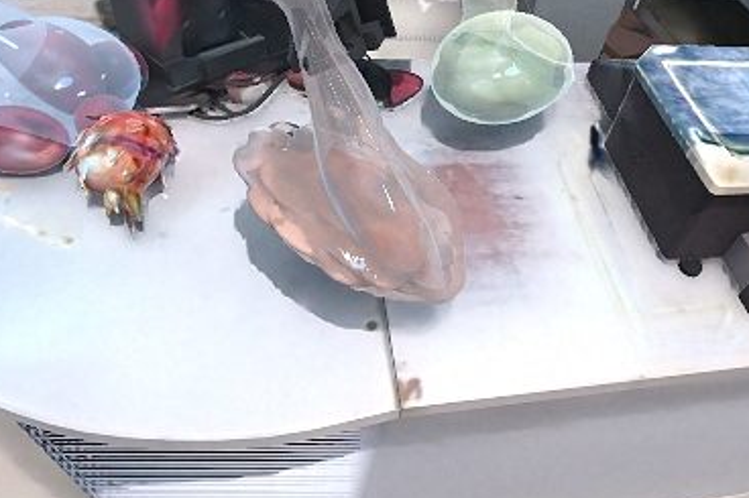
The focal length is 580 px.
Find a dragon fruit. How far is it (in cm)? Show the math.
Position in the image: (131, 139)
Endpoints: (98, 195), (150, 114)
Span in the image = √((150 − 98)² + (195 − 114)²) = 96 px
Real span ≈ 11.5 cm
Distance = focal length × real span ÷ span in the image = 580 × 11.5 ÷ 96 = 69.5 cm
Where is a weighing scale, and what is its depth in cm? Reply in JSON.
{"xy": [715, 96], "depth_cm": 78.1}
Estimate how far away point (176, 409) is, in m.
0.557
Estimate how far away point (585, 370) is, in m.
0.648
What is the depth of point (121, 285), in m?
0.638
